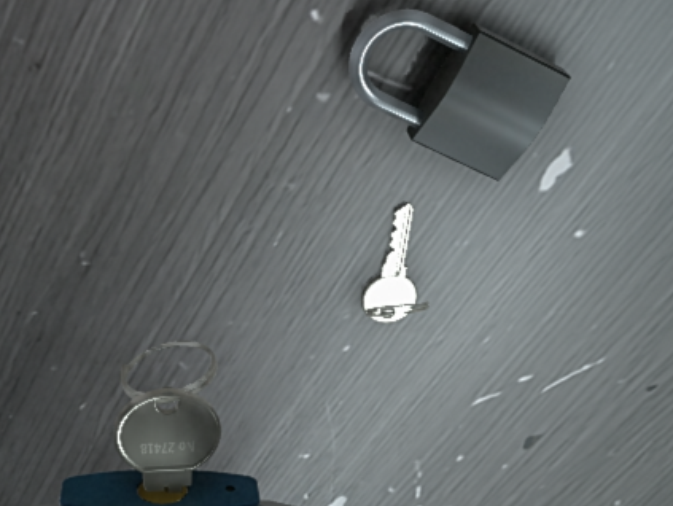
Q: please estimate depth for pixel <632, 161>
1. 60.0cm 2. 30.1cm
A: 2. 30.1cm
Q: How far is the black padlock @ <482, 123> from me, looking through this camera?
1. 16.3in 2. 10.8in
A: 2. 10.8in
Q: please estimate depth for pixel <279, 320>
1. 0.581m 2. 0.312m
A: 2. 0.312m
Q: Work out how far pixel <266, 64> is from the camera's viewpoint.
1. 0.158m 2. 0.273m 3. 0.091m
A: 2. 0.273m
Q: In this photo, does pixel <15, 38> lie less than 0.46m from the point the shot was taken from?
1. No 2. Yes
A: 2. Yes
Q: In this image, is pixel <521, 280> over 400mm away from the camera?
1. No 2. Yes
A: 1. No
